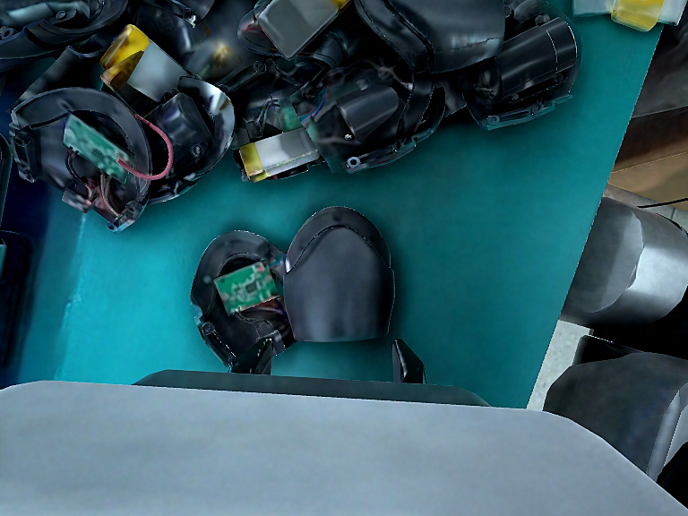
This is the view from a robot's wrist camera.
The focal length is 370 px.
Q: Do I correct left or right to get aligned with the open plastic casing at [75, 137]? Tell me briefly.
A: Left for the open plastic casing at [75, 137].
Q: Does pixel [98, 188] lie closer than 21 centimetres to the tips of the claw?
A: Yes
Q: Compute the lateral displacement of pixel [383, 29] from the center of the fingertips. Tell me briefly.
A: About 2.0 centimetres right.
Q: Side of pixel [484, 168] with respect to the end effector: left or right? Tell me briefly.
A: Right, I think.
